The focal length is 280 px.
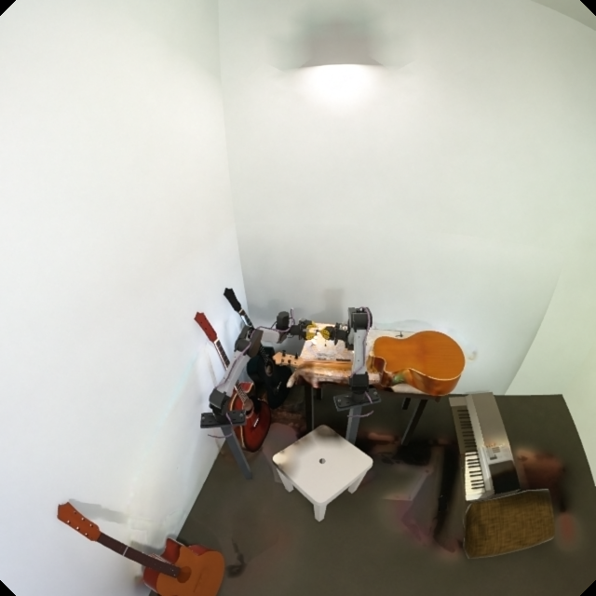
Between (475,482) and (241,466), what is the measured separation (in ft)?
4.717

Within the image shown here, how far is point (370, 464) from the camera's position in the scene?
115.4 cm

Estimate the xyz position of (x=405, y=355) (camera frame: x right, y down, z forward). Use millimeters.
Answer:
(520, 277, 1283)

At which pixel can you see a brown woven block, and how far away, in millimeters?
(520, 510), 927 millimeters

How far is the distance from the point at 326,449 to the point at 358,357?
1.691ft

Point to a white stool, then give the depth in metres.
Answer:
[315, 477], 1.120 metres

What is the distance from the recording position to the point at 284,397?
2.024 m

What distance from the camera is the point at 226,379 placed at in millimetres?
1114

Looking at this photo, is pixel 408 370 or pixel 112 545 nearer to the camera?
pixel 112 545

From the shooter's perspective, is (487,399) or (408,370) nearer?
(408,370)

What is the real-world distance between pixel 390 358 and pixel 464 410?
1063 mm

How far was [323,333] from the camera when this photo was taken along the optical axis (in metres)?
1.486

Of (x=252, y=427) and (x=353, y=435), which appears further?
(x=252, y=427)

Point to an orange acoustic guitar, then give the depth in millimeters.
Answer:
[441, 371], 1161 millimeters

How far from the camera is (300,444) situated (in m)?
1.281

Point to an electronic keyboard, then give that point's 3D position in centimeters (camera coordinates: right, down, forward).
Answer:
(493,470), at (122.7, 108.6, 124.5)

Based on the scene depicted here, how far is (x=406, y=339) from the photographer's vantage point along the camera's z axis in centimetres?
138.0

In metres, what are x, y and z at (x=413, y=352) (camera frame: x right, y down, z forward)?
(0.569, 0.267, 1.292)

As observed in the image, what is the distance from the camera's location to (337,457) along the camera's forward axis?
120.3cm

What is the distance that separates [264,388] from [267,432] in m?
0.311

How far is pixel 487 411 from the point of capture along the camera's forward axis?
1638 mm
